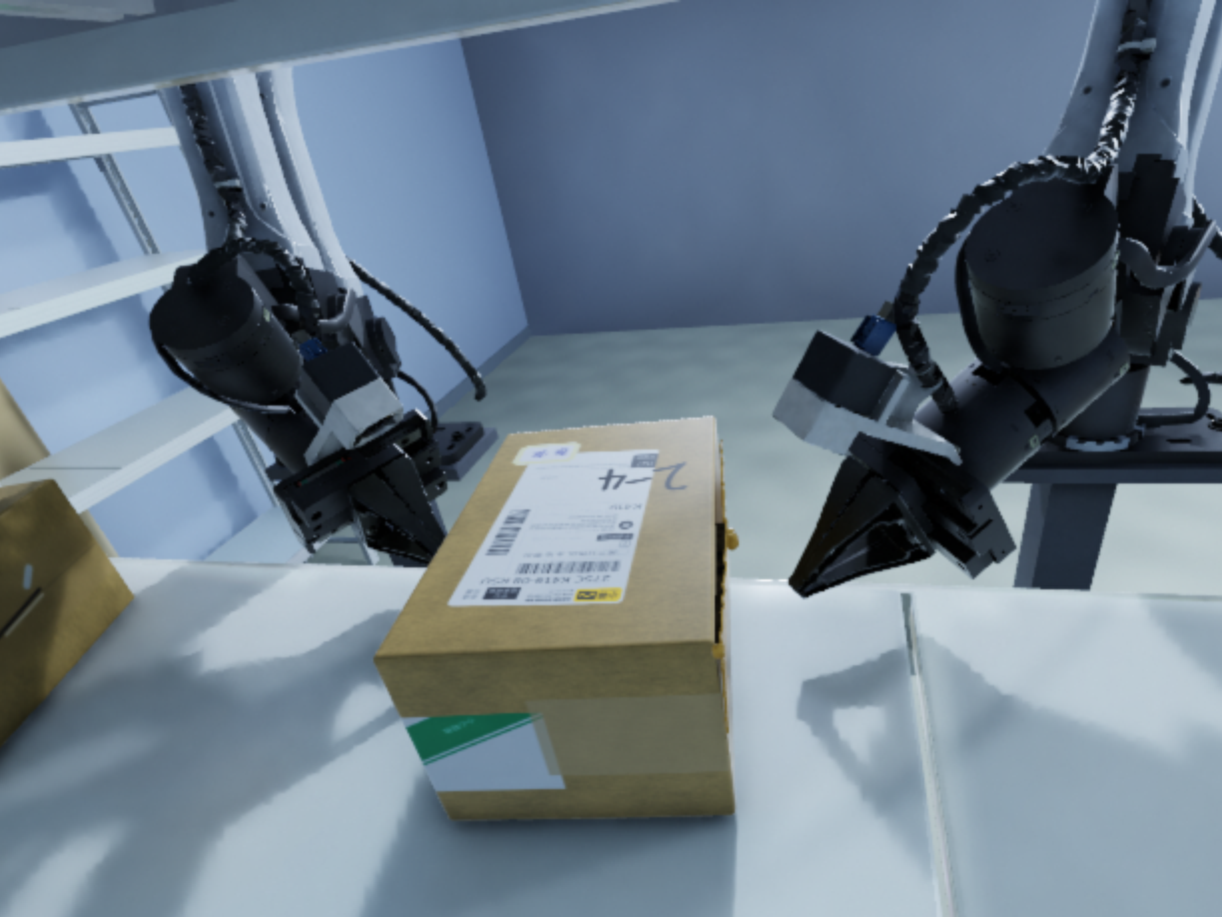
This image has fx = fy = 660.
- Can you estimate how long the brown parcel located at column 552, row 650 is? Reply in plain English.
- It's about 0.210 m long.
- Grasp planning: width of the brown parcel located at column 552, row 650? Reply in plain English.
- Looks like 0.137 m.
- Give me the range from the camera to the brown parcel located at column 552, row 650. Reply in plain English.
- 0.245 m from the camera.
